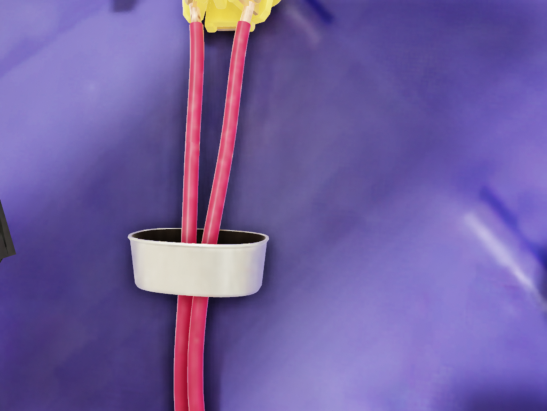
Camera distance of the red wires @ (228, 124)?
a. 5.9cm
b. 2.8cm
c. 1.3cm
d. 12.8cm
d
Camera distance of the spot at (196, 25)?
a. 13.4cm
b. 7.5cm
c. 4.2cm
a
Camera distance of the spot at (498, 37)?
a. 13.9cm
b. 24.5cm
a
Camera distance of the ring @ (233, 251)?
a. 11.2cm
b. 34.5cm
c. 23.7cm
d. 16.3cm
a
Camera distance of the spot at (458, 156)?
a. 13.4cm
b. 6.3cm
a
